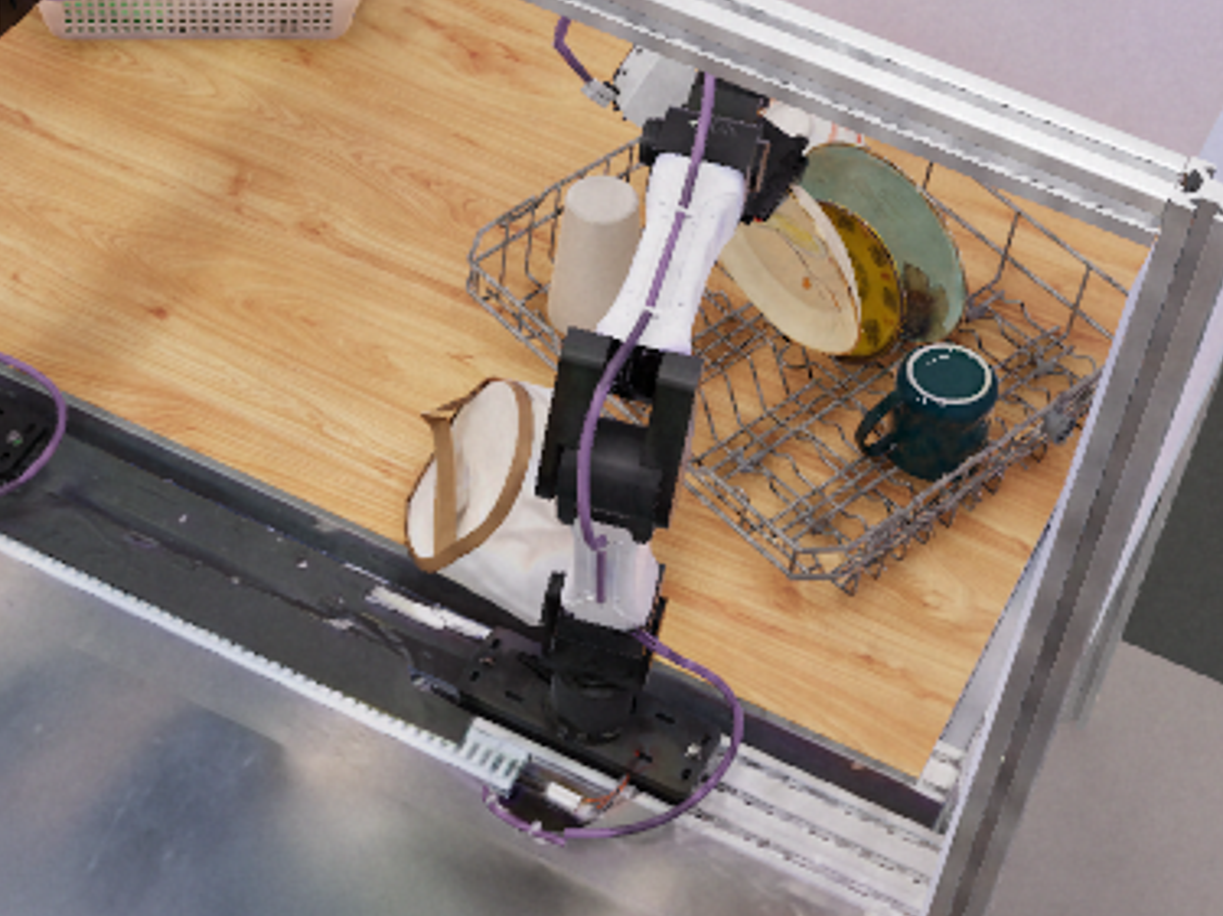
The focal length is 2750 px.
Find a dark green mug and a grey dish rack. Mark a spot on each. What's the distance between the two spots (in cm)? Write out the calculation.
Dark green mug: pixel (960, 389), depth ≈ 225.9 cm
Grey dish rack: pixel (1058, 422), depth ≈ 225.5 cm
Offset in the image plane ≈ 8.4 cm
Depth offset = 225.9 - 225.5 = 0.4 cm
Total distance = √(offset in the image plane² + depth offset²) = √(8.4² + 0.4²) = 8.4 cm
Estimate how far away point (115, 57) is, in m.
2.581
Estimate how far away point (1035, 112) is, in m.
1.143
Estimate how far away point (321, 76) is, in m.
2.587
